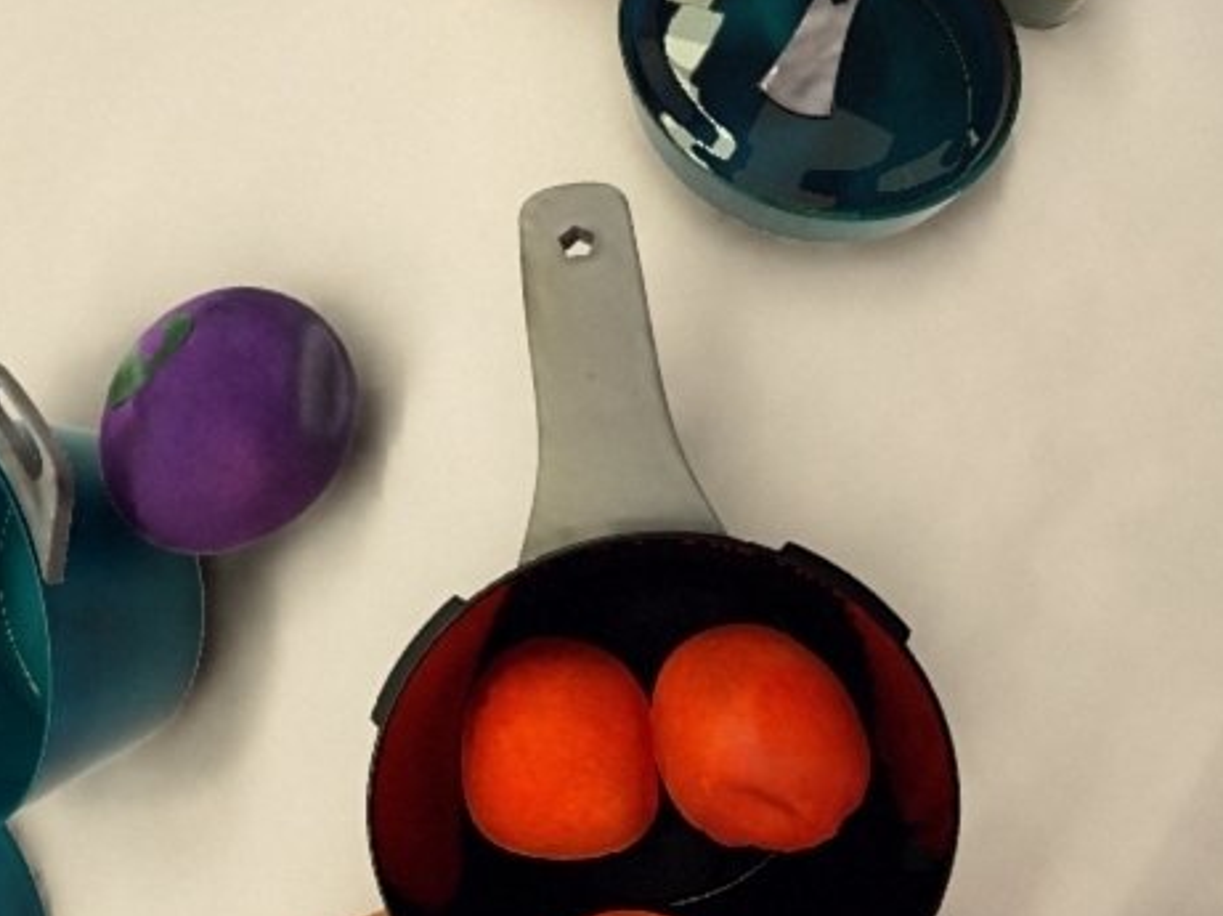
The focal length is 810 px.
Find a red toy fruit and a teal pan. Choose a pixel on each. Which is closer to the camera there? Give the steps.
Red toy fruit: pixel (765, 723), depth ≈ 16.7 cm
Teal pan: pixel (720, 200), depth ≈ 20.4 cm
Comparison: 16.7 < 20.4
Closer to the camera: red toy fruit
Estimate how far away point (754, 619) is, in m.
0.220
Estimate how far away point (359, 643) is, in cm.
22.7
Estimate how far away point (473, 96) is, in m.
0.217
